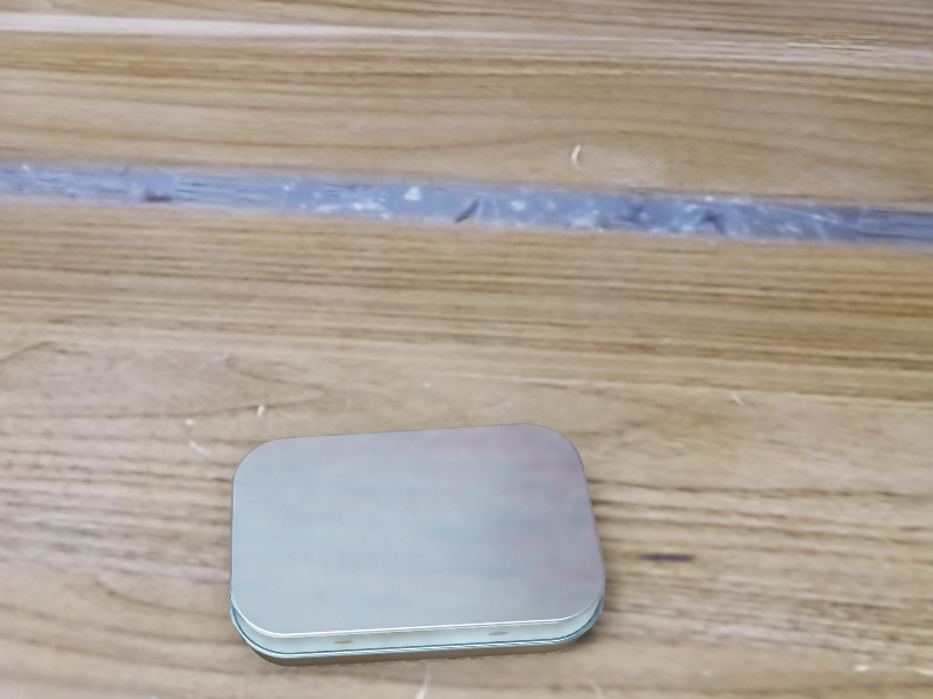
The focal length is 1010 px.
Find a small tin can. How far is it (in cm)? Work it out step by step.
Pixel: (420, 533)
Opposite edges: (230, 554), (598, 534)
Size in pixels = sqrt((598 - 230)**2 + (554 - 534)**2) = 369 px
True size ~ 9.5 cm
Distance from the camera = focal length * true size / size in pixels = 1010 * 9.5 / 369 = 26.0 cm
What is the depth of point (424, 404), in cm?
31.3
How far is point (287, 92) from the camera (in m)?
0.400
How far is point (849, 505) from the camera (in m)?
0.286
